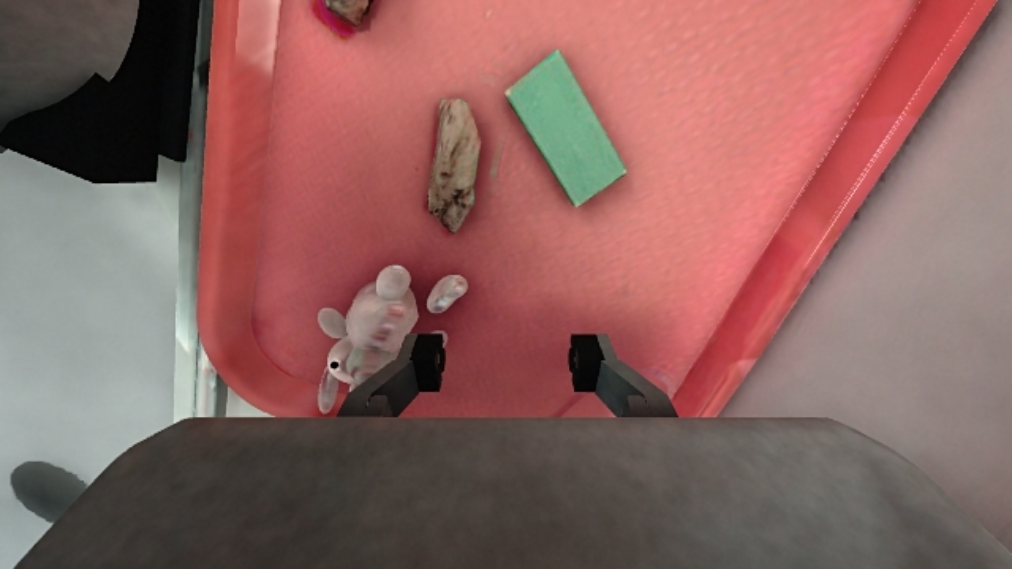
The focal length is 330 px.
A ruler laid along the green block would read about 62 mm.
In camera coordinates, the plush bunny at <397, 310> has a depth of 170 mm.
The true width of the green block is 30 mm.
